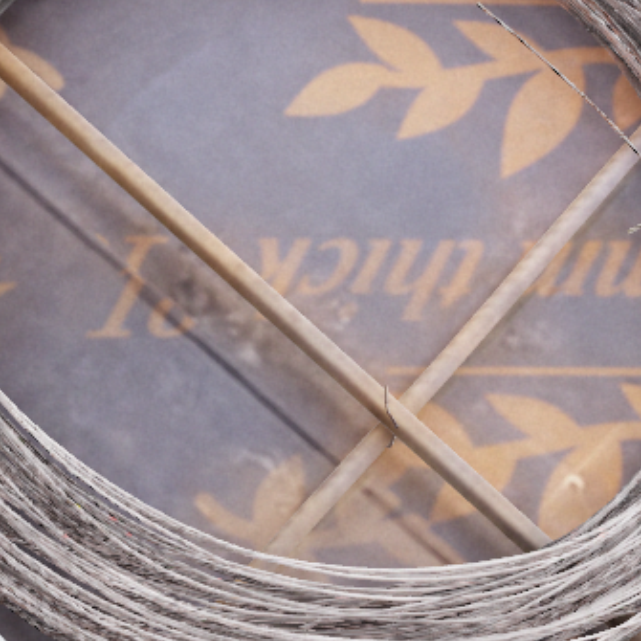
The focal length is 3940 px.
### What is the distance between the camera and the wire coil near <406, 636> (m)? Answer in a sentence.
The camera is 1.52 m from the wire coil near <406, 636>.

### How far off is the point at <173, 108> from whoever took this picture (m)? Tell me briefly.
About 1.66 m.

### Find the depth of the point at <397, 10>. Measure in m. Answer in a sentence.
That's 1.70 m.

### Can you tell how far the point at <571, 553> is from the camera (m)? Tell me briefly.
Maybe 1.52 m.

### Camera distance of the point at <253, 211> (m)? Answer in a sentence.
It's about 1.64 m away.

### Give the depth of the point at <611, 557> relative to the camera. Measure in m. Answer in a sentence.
The depth is 1.52 m.

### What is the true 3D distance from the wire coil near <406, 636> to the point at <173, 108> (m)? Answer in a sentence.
It's about 0.27 m.

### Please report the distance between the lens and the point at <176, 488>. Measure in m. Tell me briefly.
Approximately 1.58 m.

